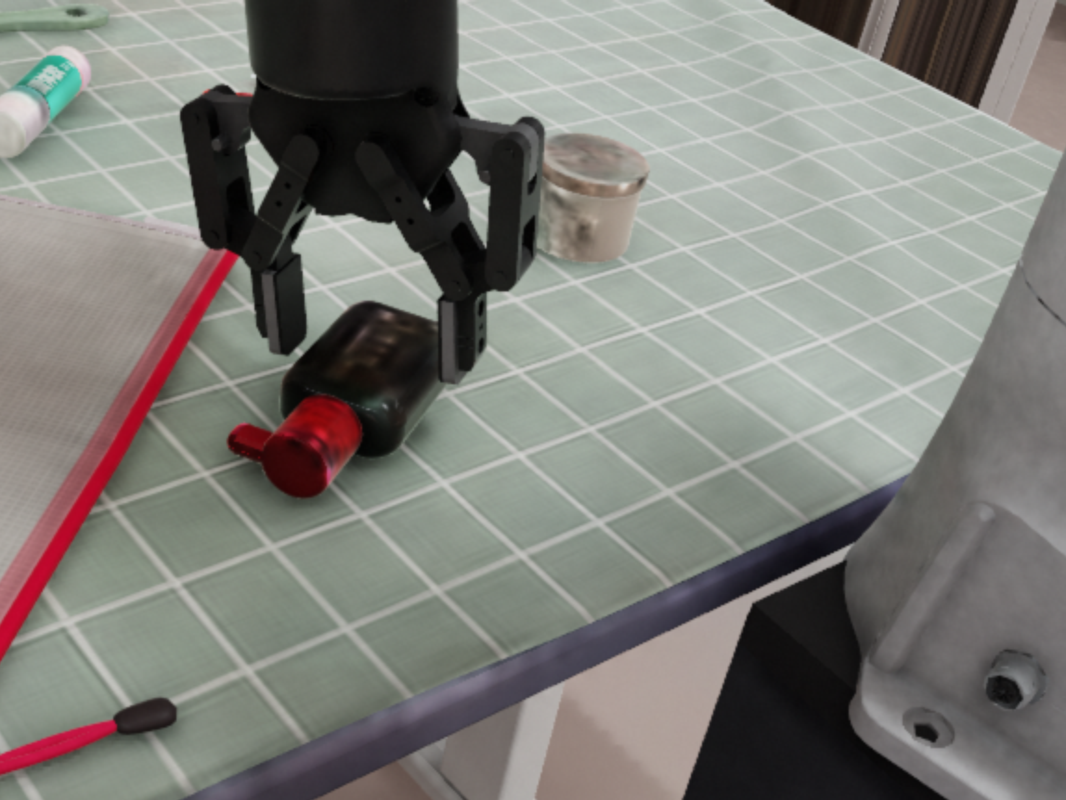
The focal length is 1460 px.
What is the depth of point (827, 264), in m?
0.767
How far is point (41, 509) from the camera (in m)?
0.519
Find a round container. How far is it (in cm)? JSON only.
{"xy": [569, 225], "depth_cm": 72.0}
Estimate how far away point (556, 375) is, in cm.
64.3
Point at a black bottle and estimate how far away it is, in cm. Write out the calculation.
Location: (381, 379)
Edges: (317, 339), (421, 417)
Span in pixels = sqrt((421 - 317)**2 + (417 - 339)**2) = 130 px
Real span ~ 5.3 cm
Depth = focal length * real span / span in pixels = 1460 * 5.3 / 130 = 59.5 cm
